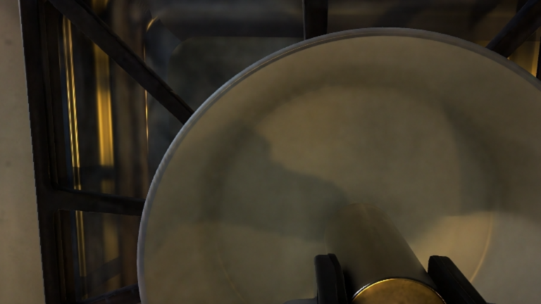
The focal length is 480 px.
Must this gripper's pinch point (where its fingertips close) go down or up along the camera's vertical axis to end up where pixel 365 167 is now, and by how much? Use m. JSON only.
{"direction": "up", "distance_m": 0.037}

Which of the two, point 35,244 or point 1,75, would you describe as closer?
point 1,75

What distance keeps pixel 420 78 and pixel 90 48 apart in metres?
0.185

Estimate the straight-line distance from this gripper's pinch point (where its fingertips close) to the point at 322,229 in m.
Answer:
0.078

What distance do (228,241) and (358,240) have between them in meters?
0.093

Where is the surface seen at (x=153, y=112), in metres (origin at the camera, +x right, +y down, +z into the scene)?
(-0.076, -0.025, 0.315)

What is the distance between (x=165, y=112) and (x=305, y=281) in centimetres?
14.4

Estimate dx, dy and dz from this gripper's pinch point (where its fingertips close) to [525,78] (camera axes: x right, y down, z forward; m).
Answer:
(0.050, -0.070, 0.001)

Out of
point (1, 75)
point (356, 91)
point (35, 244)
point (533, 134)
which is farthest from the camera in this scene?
point (35, 244)

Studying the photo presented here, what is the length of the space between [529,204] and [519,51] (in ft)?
0.410

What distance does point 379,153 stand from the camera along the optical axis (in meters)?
0.231

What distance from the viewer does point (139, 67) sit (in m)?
0.234

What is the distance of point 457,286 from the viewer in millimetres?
136

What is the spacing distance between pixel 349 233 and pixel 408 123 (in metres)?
0.076

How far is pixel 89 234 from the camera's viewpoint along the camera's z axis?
0.297m

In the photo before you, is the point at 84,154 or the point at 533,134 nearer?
the point at 533,134

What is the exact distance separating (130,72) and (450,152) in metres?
0.159

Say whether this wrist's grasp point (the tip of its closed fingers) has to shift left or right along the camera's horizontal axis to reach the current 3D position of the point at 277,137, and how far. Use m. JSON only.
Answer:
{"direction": "left", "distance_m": 0.033}

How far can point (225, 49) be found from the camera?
0.306 meters

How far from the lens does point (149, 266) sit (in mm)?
187

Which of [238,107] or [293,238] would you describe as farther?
[293,238]

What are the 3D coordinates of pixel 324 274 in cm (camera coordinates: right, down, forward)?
(1.6, 3.6, 14.4)

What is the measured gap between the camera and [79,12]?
0.754 feet

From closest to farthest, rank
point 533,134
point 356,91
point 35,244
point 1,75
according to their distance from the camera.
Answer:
point 533,134 < point 356,91 < point 1,75 < point 35,244

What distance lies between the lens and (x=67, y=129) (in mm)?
279

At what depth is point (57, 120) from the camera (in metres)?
0.257

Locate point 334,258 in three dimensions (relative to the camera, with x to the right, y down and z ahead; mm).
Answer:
(20, 34, 154)
